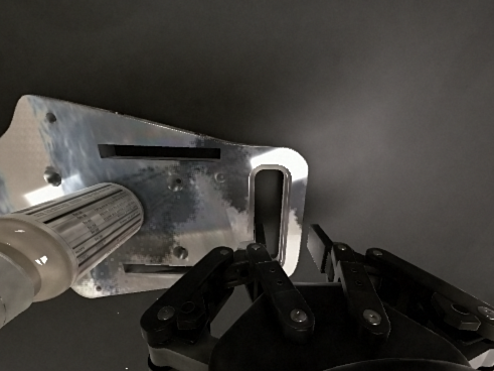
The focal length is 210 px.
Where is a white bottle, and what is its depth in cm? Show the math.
Location: (76, 246)
Edge pixels: (46, 201), (73, 284)
Size in the image = √((73 - 46)² + (284 - 201)²) = 87 px
Physical size ≈ 5.0 cm
Distance from the camera = focal length × physical size / size in the image = 210 × 5.0 / 87 = 12.1 cm
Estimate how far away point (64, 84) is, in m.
0.167
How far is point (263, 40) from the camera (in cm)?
15.6
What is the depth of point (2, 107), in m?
0.173
